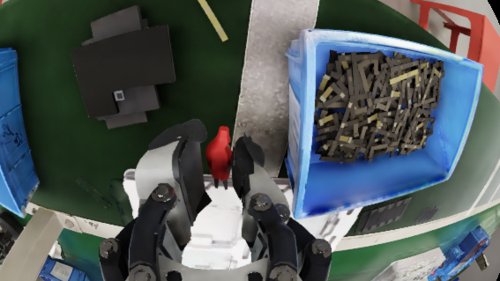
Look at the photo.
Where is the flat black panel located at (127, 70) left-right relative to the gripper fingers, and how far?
left 6.7 cm
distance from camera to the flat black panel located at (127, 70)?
approx. 13.4 cm
